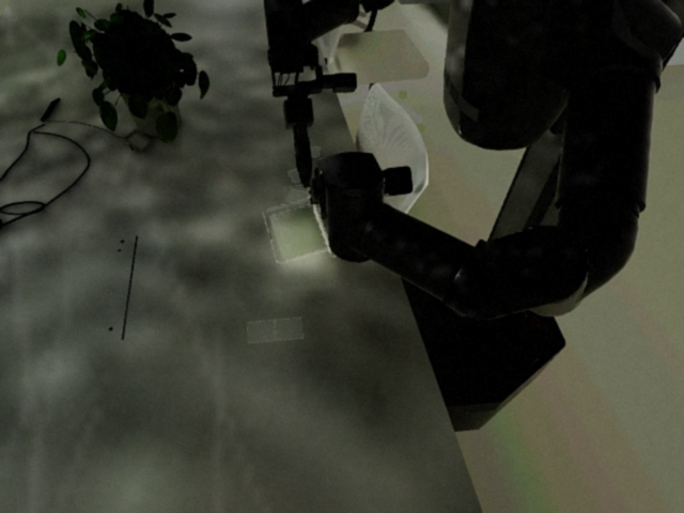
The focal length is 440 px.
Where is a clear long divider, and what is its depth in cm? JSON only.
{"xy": [294, 326], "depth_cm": 87.5}
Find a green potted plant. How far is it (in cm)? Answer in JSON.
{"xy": [140, 76], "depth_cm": 110.2}
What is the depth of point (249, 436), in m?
0.739
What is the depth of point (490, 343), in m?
1.338
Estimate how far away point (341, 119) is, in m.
1.345
